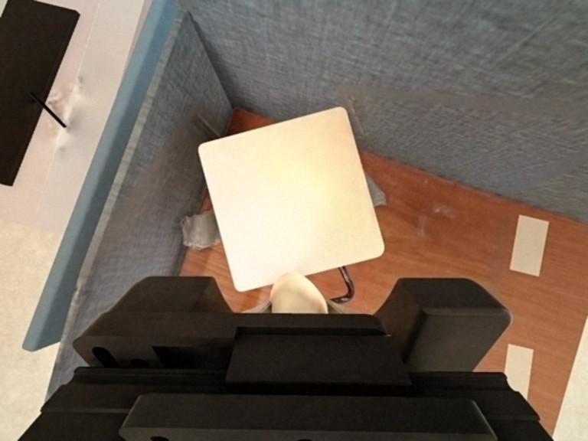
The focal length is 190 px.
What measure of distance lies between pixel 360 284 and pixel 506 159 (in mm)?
225

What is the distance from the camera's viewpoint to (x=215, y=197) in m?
0.183

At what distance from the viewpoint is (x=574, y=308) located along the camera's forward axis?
274mm

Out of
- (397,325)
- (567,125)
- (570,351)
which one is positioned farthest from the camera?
(570,351)

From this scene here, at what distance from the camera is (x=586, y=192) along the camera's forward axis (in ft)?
0.750

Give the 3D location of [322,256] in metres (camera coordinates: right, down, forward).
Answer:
(0.027, 0.033, 0.180)

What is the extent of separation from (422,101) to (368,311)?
0.262 m

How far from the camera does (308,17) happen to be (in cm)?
14.3

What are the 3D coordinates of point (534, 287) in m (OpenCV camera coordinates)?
(0.344, 0.096, 0.275)

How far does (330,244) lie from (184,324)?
15.4 cm

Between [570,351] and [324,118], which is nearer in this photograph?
[324,118]

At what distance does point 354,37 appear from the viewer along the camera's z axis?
0.146 m

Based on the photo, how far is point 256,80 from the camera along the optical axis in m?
0.231

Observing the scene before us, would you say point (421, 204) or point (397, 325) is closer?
point (397, 325)

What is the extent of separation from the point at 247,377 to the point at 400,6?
0.195 m

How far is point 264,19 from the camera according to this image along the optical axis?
155 millimetres

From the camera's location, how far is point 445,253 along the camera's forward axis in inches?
10.96
